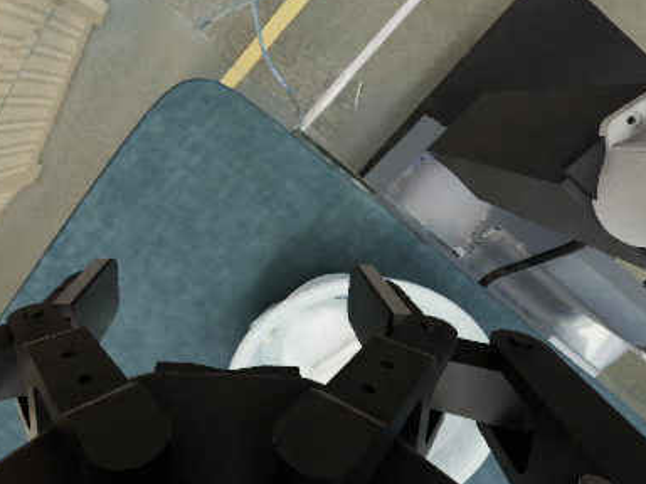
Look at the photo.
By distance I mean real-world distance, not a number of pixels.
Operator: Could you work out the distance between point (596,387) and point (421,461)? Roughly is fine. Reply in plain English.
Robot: I get 0.59 m.
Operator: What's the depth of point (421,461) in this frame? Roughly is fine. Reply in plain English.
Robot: 0.07 m from the camera.
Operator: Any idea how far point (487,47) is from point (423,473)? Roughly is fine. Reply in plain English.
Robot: About 1.07 m, straight-line.
